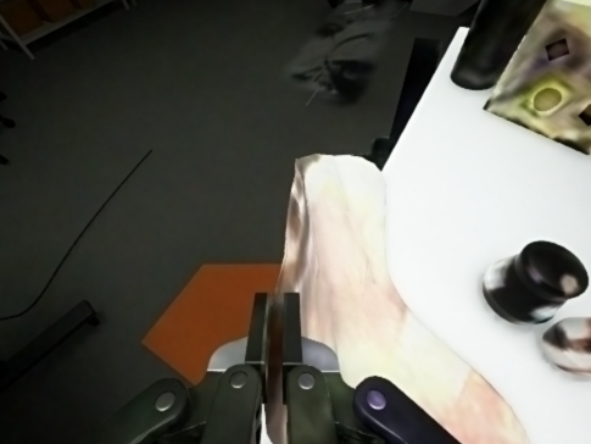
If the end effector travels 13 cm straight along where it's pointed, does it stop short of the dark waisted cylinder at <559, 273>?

no

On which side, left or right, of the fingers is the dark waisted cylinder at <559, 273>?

right

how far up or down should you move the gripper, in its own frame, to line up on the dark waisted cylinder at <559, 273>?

down 3.2 cm

